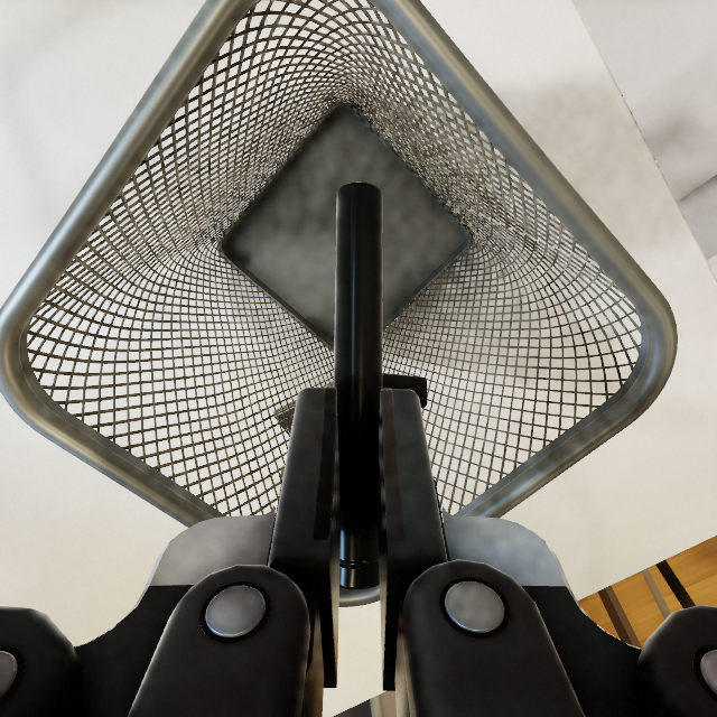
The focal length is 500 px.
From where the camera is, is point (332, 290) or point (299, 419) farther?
point (332, 290)

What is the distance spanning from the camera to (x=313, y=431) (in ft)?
0.23

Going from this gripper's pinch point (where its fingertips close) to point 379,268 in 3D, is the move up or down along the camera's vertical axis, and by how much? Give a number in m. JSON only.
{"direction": "up", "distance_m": 0.030}

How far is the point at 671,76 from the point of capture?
0.29 m

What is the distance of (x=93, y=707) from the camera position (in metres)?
0.04

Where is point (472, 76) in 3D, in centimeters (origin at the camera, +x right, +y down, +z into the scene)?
(1.6, -4.0, 7.0)

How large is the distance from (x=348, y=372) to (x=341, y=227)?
0.088 ft

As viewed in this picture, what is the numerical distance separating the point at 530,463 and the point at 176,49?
0.10m

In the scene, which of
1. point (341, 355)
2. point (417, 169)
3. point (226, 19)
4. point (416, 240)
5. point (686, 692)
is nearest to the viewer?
point (686, 692)

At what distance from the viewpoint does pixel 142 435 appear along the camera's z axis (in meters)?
0.11

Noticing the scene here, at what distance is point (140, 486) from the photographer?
0.334ft

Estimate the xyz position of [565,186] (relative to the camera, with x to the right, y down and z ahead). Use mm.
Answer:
(32, -26, 77)

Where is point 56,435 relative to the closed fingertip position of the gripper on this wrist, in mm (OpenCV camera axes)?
(-58, 1, 9)

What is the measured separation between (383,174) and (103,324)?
0.354ft

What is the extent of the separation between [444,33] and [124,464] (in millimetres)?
94

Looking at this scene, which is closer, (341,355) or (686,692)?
(686,692)

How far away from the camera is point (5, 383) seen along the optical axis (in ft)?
0.30

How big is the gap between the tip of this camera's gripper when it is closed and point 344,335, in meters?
0.02

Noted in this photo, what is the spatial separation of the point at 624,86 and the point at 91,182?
318mm

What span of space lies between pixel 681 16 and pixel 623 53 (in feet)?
0.11

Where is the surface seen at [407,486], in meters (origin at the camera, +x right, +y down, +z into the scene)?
(0.006, 0.015, 0.060)

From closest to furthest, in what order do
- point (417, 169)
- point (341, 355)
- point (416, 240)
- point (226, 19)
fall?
point (226, 19) → point (341, 355) → point (417, 169) → point (416, 240)

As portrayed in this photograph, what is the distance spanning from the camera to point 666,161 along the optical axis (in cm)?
30.9

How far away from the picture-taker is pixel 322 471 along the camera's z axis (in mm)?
62

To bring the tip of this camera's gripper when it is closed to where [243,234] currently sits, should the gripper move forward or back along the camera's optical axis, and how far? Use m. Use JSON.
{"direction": "forward", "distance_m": 0.100}

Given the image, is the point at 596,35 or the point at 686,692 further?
the point at 596,35

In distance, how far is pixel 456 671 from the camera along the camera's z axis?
37 mm
